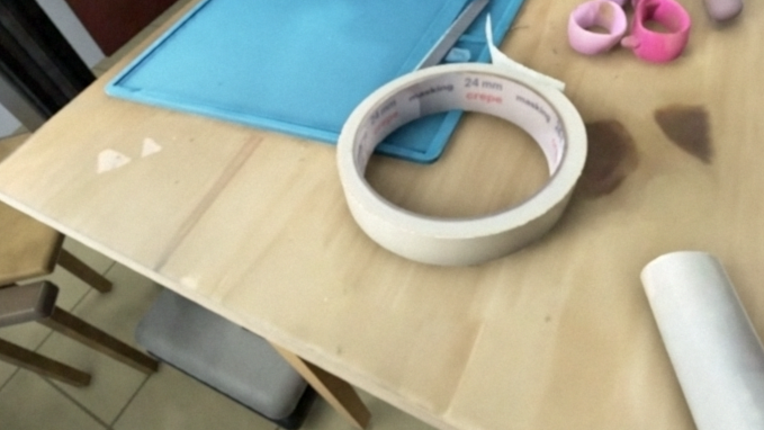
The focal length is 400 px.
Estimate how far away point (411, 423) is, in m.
0.929
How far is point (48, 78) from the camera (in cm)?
53.4
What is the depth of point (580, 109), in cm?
19.0
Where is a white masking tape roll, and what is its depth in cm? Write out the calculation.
Position in the image: (356, 145)
Endpoints: (363, 229), (563, 92)
Size in the image = sqrt((563 - 363)**2 + (229 - 92)**2) = 242 px
Physical size ~ 10.2 cm
Distance from the camera = focal length * physical size / size in the image = 400 * 10.2 / 242 = 16.9 cm
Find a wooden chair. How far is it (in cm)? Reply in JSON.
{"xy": [3, 250], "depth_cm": 67.6}
